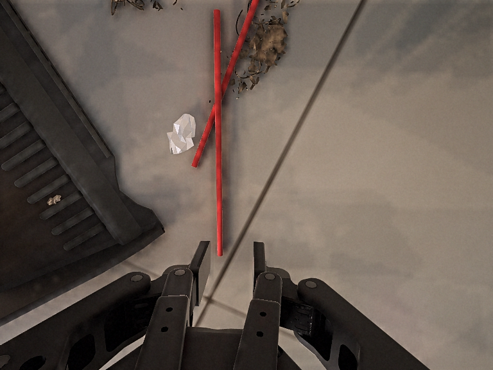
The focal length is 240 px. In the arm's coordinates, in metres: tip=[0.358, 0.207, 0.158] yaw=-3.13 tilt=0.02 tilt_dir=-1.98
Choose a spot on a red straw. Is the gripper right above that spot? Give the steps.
Red straw: at (217, 150)
Going straight down, the gripper lands at: (237, 217)
Offset right in the image ≈ -0.019 m
Offset up in the image ≈ 0.065 m
Image right, in the arm's axes = (cos(yaw), sin(yaw)) = (cos(-3.13), sin(-3.13)) = (-1.000, -0.012)
Image up, in the arm's axes = (-sin(yaw), cos(yaw)) = (0.012, -1.000)
Move = offset right × image right + offset up × image up = -0.019 × (-1.000, -0.012) + 0.065 × (0.012, -1.000) = (0.020, -0.065) m
New position = tip + move = (0.358, 0.207) + (0.020, -0.065) = (0.378, 0.142) m
Distance to move = √(0.020² + (-0.065)²) = 0.068 m
Lined up (within 0.02 m)? 0.068 ≥ 0.02, so no
